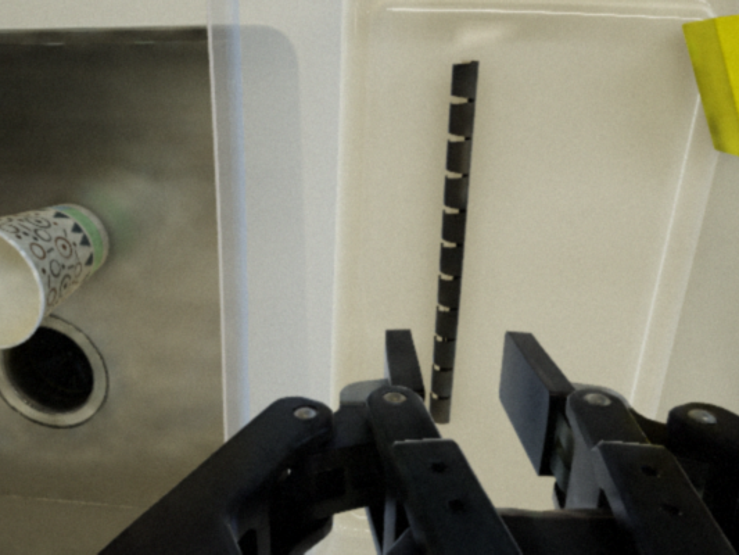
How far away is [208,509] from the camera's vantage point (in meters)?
0.09

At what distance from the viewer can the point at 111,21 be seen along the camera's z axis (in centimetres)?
26.4

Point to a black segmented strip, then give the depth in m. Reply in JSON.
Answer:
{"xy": [451, 226], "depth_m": 0.264}

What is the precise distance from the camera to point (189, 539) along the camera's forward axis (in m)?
0.08

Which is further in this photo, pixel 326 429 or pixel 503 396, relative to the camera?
pixel 503 396

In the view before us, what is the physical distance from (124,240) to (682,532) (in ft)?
1.54

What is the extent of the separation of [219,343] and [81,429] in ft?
0.58

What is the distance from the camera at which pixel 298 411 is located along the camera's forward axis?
0.12m

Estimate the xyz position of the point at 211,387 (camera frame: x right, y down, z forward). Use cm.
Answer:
(-13.8, 9.6, 51.6)

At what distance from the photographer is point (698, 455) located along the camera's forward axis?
0.12 meters

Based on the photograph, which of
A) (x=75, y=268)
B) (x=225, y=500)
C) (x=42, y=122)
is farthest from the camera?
(x=42, y=122)

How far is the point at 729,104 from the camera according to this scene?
0.22 metres

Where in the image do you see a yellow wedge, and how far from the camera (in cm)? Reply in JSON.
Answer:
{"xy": [731, 70], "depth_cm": 21.7}

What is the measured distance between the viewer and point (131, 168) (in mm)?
458

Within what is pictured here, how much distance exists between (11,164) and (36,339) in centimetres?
18.3

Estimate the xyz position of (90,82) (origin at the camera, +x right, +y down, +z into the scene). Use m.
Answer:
(-0.208, -0.145, 0.438)

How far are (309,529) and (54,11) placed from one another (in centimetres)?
25.9

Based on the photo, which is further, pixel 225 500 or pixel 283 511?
pixel 283 511

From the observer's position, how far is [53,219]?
0.42m
